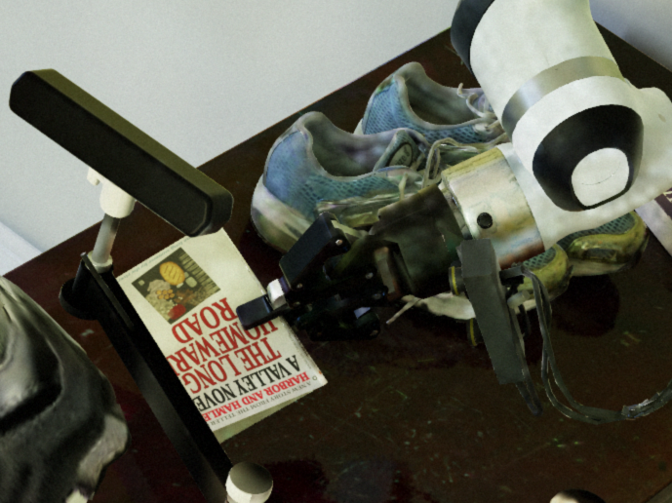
The point at 256,152 has a depth from the camera of 2.81 metres.
The distance from the camera to the point at 645,60 is 3.06 metres.
The camera depth at the point at 228,415 is 2.43 metres.
The depth of the point at 145,77 is 3.56 metres.
The depth of the point at 241,185 is 2.77 metres.
In this image, the depth of the point at 175,20 is roughly 3.50 metres.
From the lens, the point at 347,416 is about 2.58 metres away.
